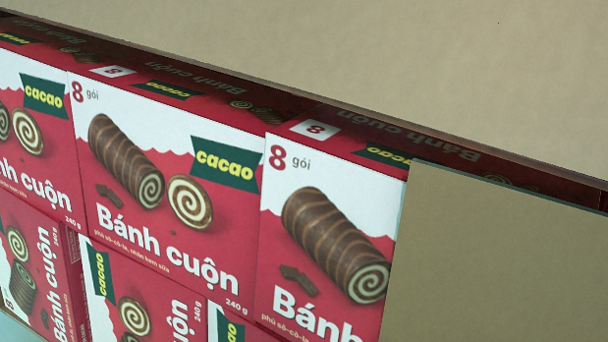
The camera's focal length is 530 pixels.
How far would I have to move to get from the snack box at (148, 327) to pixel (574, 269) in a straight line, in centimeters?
Roughly 23.3 centimeters
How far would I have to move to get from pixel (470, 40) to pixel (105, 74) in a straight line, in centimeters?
Roughly 17.8 centimeters
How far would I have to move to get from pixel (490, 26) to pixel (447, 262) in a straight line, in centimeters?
Roughly 7.8 centimeters
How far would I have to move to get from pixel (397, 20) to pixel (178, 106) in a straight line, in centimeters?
Roughly 10.5 centimeters
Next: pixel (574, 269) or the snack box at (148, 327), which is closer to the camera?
Pixel (574, 269)
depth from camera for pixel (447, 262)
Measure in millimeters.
Roughly 176 millimeters
